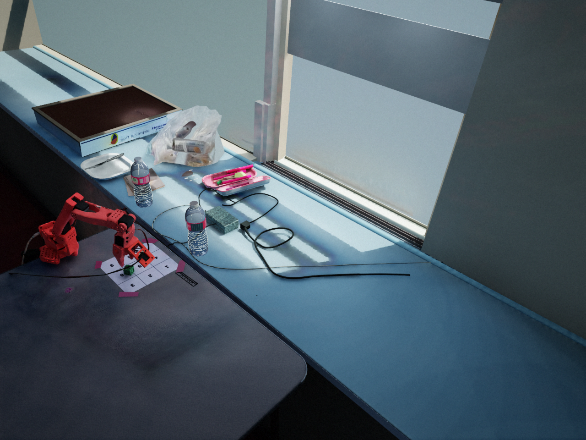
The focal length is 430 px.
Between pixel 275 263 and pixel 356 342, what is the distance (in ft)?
1.28

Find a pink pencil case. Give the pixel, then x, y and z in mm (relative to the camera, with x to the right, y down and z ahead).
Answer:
[255,182], at (-155, -155, 1770)

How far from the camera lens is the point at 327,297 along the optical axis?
134.6cm

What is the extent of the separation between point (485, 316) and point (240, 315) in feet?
2.48

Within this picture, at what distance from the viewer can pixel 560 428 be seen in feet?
3.45

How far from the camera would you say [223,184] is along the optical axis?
180.8cm

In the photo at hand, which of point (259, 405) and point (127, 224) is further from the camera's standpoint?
point (127, 224)

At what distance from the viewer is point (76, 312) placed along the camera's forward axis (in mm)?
1170

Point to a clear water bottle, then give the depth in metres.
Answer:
[194,238], 1.403 metres

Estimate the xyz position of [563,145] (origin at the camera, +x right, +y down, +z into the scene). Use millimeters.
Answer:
(706, -194, 1125)

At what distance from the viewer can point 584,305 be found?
1.25 m

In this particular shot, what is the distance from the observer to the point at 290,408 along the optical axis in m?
1.38

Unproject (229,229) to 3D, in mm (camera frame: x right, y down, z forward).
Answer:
(-232, 34, 1562)

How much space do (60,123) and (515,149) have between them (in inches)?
75.05

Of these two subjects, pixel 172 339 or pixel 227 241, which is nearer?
pixel 172 339

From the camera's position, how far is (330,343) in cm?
120.5

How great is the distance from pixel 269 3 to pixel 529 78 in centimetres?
99.3

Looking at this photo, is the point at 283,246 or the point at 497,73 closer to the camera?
the point at 497,73

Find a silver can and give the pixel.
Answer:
(190,145)

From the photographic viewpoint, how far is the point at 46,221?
102.33 inches

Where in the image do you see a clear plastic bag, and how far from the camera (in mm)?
(159, 142), 1961 mm

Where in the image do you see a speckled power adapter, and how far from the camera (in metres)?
(225, 222), 1.554 metres
